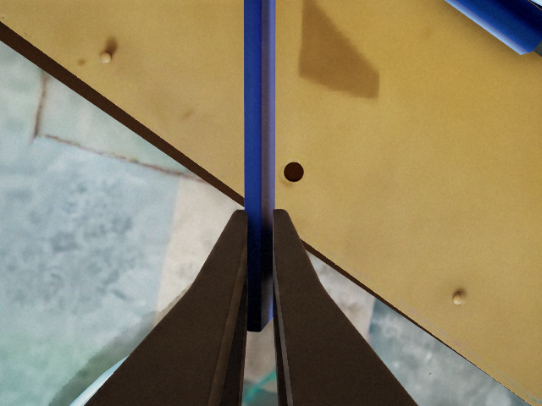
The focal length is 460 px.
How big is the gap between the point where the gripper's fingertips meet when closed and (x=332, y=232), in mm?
79

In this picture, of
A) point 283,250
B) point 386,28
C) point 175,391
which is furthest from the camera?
point 386,28

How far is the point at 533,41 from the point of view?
17.0cm

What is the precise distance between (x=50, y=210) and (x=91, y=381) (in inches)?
3.30

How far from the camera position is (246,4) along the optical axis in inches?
4.01

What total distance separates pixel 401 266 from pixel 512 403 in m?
0.095

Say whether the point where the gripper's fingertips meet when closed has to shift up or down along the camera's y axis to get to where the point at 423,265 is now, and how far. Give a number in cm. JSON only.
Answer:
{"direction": "down", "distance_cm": 2.0}

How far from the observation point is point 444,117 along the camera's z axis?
0.184 meters

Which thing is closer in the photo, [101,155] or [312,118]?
[312,118]

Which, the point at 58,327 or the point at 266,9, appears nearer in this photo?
the point at 266,9

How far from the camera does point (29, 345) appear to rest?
217mm

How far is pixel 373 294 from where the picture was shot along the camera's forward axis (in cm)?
19.1

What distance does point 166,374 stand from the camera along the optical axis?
0.060 m

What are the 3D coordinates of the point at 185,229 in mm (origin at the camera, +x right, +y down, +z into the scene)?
(-40, 12, 211)

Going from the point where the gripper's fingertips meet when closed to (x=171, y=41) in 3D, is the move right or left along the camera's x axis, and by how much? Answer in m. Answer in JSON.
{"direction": "left", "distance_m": 0.037}

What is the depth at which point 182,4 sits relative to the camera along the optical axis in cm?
18.1

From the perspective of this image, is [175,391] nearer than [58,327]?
Yes

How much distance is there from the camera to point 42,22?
0.182 metres

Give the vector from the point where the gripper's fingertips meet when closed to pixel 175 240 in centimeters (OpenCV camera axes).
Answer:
(-4.2, 1.2, 9.7)

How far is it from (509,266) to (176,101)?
0.499ft

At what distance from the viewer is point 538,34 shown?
0.169 metres

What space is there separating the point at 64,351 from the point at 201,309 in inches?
6.98

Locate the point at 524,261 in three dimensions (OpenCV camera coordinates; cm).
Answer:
(10.4, 2.4, 18.8)

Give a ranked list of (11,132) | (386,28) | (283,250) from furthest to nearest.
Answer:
(11,132) > (386,28) > (283,250)

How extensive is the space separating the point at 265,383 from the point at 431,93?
0.150 meters

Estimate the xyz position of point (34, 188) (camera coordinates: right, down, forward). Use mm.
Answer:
(-109, -7, 211)

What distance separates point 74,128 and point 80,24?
47 millimetres
